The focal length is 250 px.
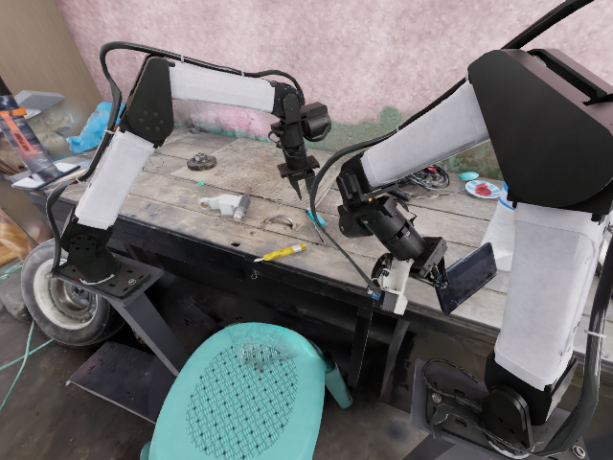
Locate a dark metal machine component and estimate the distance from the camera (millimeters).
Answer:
(198, 161), 996 millimeters

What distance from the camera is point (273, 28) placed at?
3.018 feet

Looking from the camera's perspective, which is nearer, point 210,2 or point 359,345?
point 359,345

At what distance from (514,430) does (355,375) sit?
2.094 feet

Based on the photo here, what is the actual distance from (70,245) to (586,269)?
721 mm

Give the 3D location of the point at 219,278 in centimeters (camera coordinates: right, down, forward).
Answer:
(-38.4, 22.1, 119.7)

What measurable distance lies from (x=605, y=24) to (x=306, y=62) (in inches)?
33.45

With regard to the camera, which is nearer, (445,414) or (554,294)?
(554,294)

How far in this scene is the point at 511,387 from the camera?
259 mm

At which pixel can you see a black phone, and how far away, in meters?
(475,269), 0.458 meters

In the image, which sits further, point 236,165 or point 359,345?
point 236,165

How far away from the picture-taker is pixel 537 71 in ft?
0.506

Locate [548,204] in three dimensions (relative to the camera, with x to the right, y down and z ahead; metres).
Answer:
(0.177, -0.019, 0.166)

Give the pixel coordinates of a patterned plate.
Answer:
(477, 187)

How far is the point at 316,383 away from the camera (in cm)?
52.8

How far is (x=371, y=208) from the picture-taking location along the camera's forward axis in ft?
1.281

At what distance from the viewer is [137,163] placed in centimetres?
48.2

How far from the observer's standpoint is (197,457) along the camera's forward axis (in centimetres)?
45.6

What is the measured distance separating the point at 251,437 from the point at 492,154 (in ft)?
3.513

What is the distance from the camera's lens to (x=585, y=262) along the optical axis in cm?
17.7
